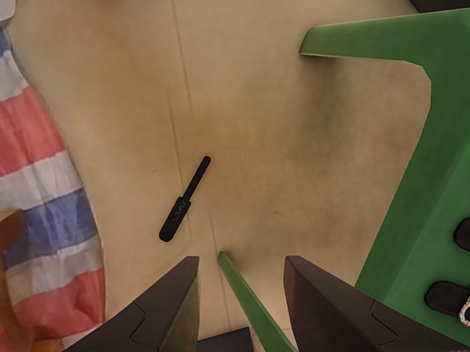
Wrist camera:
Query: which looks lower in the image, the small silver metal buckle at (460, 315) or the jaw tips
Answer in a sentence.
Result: The small silver metal buckle at (460, 315) is lower in the image.
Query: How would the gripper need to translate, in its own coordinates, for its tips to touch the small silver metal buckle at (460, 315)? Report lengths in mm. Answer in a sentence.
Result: The three-part move needed to put the fingertips on the small silver metal buckle at (460, 315) is 128 millimetres right, 69 millimetres down and 69 millimetres forward.
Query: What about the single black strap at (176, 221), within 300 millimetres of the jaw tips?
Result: no
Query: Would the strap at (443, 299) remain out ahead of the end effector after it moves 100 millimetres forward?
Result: no
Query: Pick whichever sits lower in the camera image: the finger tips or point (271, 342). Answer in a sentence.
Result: In the camera image, point (271, 342) appears lower than the finger tips.
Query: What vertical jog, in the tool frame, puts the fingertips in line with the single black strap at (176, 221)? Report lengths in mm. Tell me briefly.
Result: Shift 124 millimetres down.
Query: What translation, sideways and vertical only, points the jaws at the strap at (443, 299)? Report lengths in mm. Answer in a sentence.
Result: The in-plane displacement between the gripper axis and the strap at (443, 299) amounts to 119 millimetres right and 60 millimetres down.
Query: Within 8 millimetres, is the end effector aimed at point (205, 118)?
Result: no
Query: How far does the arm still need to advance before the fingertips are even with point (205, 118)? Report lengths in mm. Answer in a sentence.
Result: The along-axis distance from the fingertips to point (205, 118) works out to 355 millimetres.
